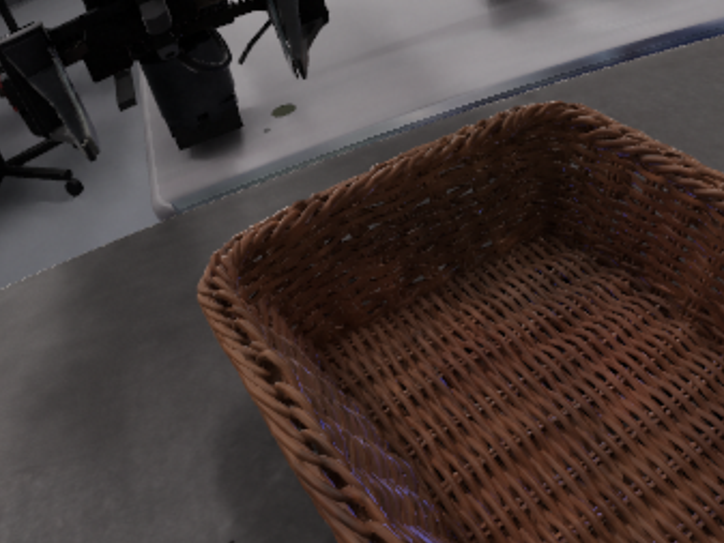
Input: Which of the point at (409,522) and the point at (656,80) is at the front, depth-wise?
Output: the point at (409,522)
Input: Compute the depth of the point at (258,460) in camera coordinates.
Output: 29.4 cm
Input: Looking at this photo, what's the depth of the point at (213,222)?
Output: 44.5 cm
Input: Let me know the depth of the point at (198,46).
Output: 49.5 cm
